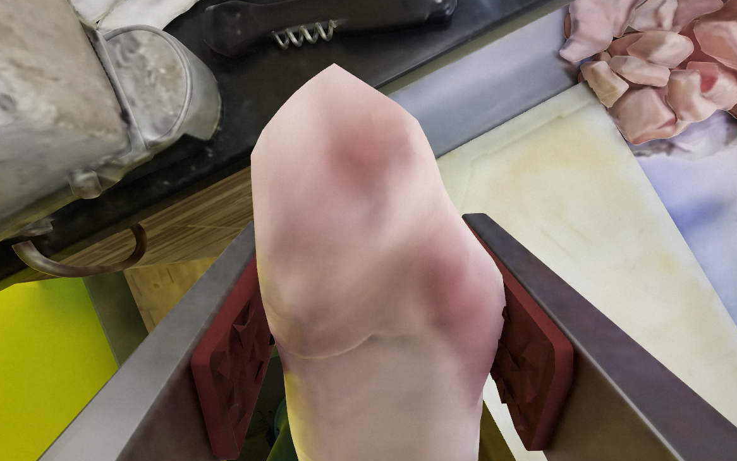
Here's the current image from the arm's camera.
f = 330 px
[INFO] the black corkscrew at <385, 9> → the small meat chunk at <661, 50> length: 0.297 m.
[INFO] closer: the small meat chunk at <661, 50> or the black corkscrew at <385, 9>: The black corkscrew.
[INFO] the surface at <689, 76> camera distance: 0.308 m.
[INFO] greater camera distance (the surface at <19, 131>, the surface at <621, 308>): The surface at <621, 308>.
